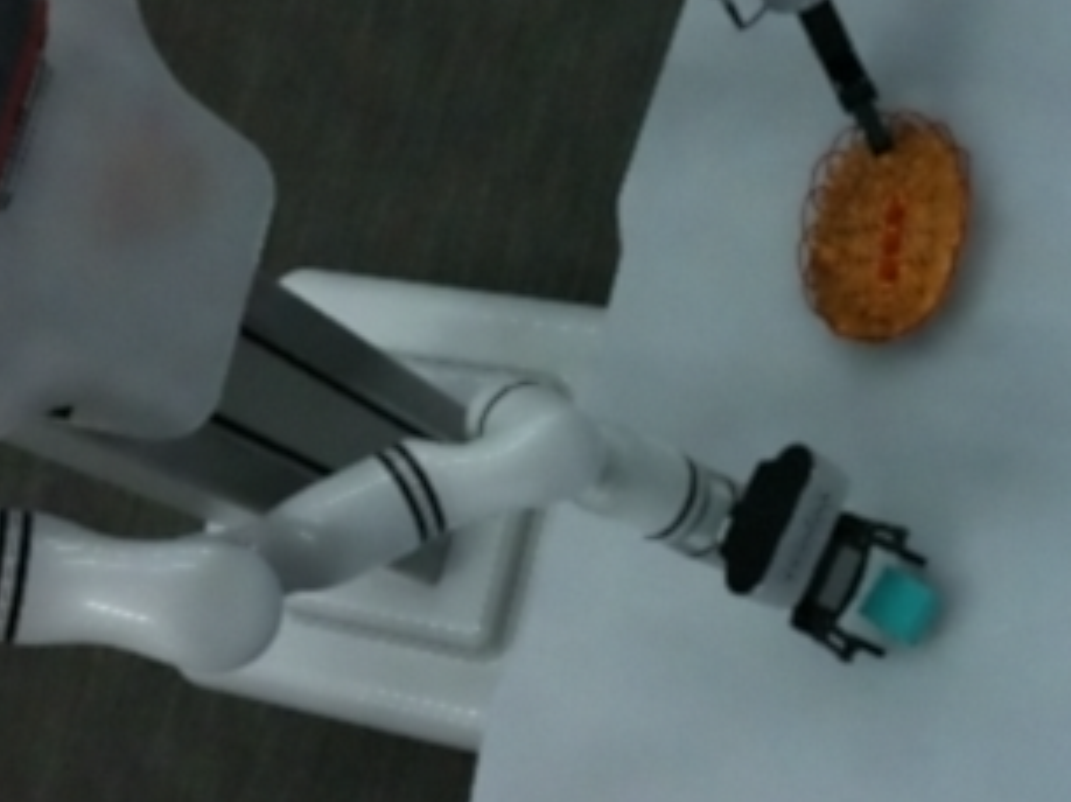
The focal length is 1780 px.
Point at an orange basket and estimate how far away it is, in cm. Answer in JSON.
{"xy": [911, 197], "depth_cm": 133.7}
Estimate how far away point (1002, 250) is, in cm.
131.1
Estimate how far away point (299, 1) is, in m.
2.52
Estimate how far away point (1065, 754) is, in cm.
121.5
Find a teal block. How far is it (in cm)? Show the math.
Position in the image: (883, 607)
Endpoints: (872, 588), (930, 625)
Size in the image = √((930 - 872)² + (625 - 588)²) = 69 px
Actual size ≈ 5.0 cm
Distance from the camera = focal length · actual size / size in the image = 1780 · 5.0 / 69 = 129.0 cm
